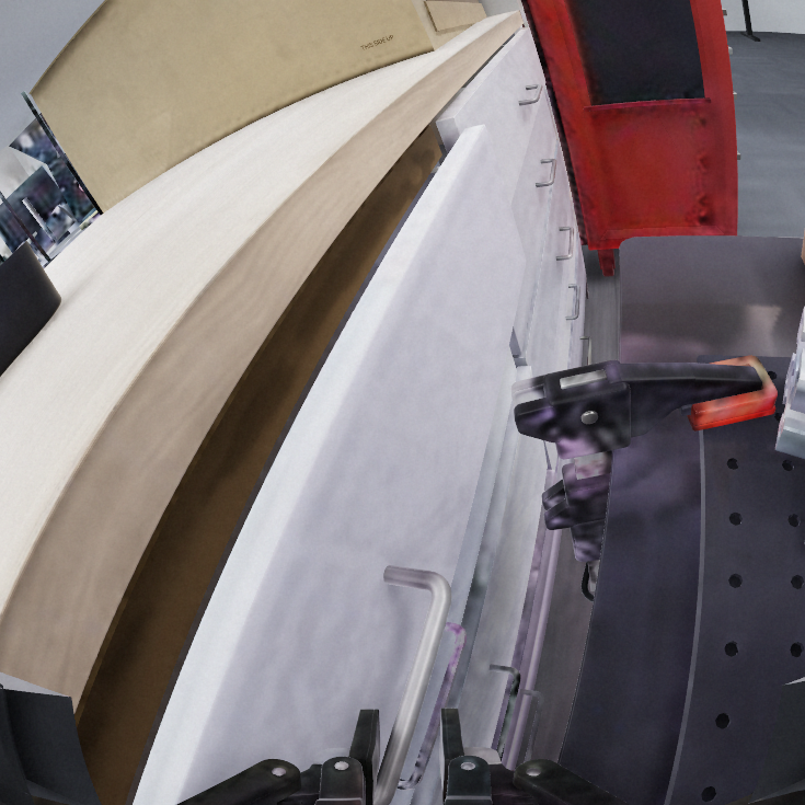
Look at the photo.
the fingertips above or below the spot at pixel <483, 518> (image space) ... below
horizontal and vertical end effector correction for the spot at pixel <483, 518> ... 62 mm to the right, then 56 mm up
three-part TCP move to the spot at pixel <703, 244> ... 199 mm to the right, then 251 mm up, then 93 mm forward
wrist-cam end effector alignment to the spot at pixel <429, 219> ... 9 mm to the right, then 232 mm up
